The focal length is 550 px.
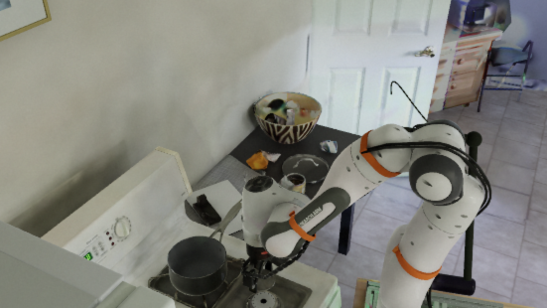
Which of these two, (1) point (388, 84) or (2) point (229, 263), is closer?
(2) point (229, 263)

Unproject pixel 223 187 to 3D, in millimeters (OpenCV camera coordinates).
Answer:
(-203, 137, 2267)

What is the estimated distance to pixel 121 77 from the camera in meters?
1.723

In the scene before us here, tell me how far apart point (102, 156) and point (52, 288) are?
1.185 metres

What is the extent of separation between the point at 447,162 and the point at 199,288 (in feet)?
2.644

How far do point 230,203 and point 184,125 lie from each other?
0.356m

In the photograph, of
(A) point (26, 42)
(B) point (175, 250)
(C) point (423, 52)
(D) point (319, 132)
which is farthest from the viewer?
(C) point (423, 52)

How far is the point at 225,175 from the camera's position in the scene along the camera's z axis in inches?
92.25

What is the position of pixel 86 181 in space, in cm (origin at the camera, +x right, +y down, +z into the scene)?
(-57.1, 8.4, 171.5)

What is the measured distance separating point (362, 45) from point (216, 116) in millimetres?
1090

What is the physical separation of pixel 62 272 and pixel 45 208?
3.452ft

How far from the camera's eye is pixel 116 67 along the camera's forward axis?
5.548 ft

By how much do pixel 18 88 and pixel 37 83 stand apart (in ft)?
0.185

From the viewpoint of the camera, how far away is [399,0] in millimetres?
2856

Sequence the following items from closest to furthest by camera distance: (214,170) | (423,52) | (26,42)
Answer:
(26,42), (214,170), (423,52)

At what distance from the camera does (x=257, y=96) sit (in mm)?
2578

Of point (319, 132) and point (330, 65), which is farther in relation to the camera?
point (330, 65)

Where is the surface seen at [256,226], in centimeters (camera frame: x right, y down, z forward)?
(-4.1, 17.8, 136.0)

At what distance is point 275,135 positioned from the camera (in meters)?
2.438

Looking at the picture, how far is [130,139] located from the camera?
1845 millimetres

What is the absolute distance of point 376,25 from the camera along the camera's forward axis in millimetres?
2923

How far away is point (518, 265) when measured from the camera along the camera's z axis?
2903 millimetres
